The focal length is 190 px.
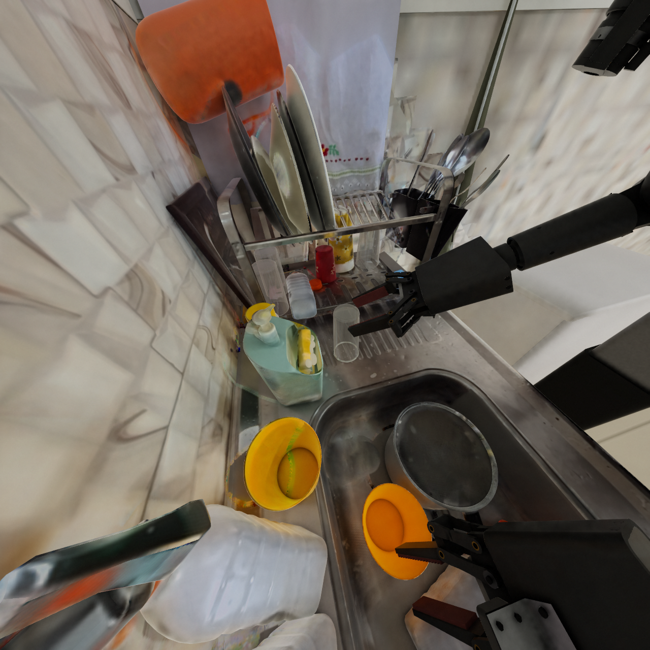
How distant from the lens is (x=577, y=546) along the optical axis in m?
0.132

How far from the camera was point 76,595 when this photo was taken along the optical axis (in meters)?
0.058

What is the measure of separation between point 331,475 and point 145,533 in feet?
1.306

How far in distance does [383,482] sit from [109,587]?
1.424 feet

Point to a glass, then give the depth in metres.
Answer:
(371, 245), 0.599 metres

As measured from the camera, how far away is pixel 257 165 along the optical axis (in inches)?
12.76

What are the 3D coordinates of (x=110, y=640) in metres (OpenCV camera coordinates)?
(-0.080, 0.117, 0.072)

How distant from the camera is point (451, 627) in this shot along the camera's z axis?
0.192 meters

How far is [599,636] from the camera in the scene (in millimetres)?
121

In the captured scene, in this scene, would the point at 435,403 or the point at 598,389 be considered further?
the point at 598,389

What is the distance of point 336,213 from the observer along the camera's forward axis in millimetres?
530

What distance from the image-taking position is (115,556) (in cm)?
6.4

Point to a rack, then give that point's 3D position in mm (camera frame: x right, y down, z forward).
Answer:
[427, 220], at (211, -215, 399)

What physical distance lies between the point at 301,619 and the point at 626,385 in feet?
2.782

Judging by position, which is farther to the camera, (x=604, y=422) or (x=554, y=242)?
(x=604, y=422)

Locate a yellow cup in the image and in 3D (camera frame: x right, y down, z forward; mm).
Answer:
(295,444), at (-49, 197, 319)

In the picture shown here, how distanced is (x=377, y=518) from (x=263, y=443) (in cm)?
27.1

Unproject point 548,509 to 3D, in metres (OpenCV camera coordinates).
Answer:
(0.339, 0.280, 0.294)

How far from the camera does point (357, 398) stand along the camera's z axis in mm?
400

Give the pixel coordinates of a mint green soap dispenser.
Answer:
(272, 356)

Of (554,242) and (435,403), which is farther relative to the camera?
(435,403)
